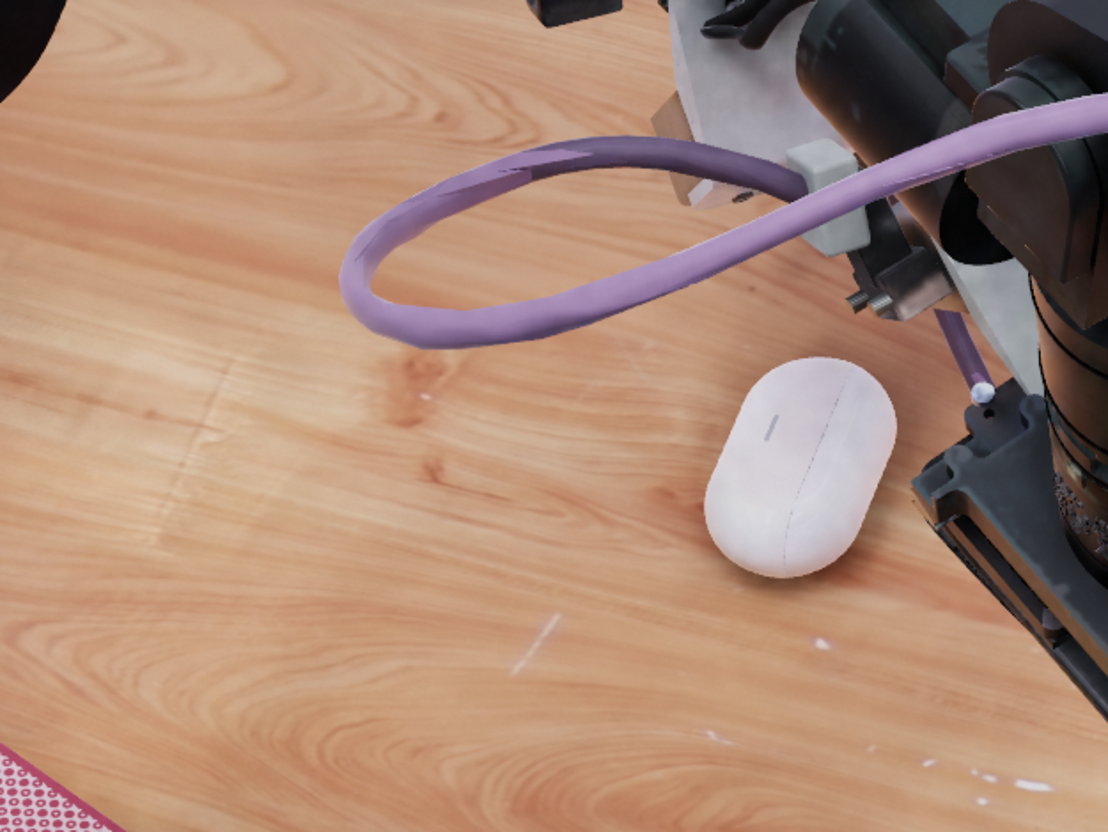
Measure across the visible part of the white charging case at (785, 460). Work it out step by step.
Real size ≈ 3.9 cm
Edge pixels: (730, 436), (871, 498)
Size in the image = √((871 - 730)² + (498 - 436)²) = 154 px
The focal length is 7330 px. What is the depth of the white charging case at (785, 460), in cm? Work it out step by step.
Distance from the camera = focal length · real size / size in the image = 7330 · 3.9 / 154 = 185.6 cm
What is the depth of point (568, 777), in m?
1.798
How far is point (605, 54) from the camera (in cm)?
197.2
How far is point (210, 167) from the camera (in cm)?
194.5
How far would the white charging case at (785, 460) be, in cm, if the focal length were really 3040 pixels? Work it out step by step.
Distance from the camera = focal length · real size / size in the image = 3040 · 3.9 / 154 = 77.0 cm
